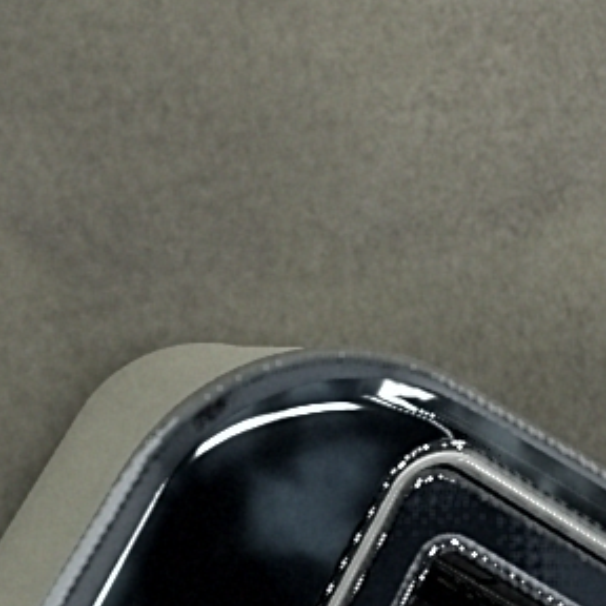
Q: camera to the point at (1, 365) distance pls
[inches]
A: 13.7 inches
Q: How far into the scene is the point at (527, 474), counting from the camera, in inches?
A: 8.2 inches
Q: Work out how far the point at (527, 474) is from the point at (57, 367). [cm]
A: 19.6 centimetres
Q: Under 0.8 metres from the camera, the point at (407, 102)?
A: yep
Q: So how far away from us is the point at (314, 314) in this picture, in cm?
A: 37.9 centimetres
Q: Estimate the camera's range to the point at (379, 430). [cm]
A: 19.9 centimetres
